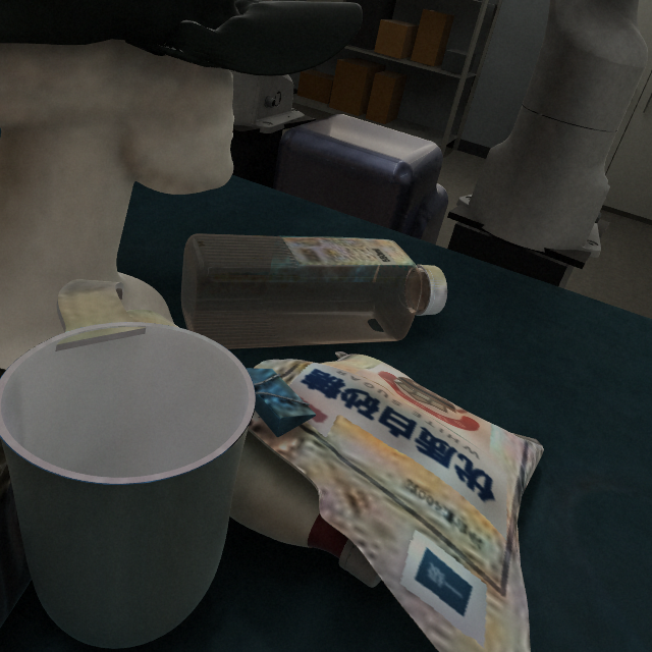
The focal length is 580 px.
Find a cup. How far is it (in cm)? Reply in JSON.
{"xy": [112, 495], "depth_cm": 16.2}
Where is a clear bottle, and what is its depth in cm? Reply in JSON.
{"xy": [338, 289], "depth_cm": 39.4}
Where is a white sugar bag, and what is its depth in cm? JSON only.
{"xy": [443, 562], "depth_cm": 21.9}
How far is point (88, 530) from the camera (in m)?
0.17
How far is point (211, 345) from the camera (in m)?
0.22
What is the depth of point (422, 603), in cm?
20.1
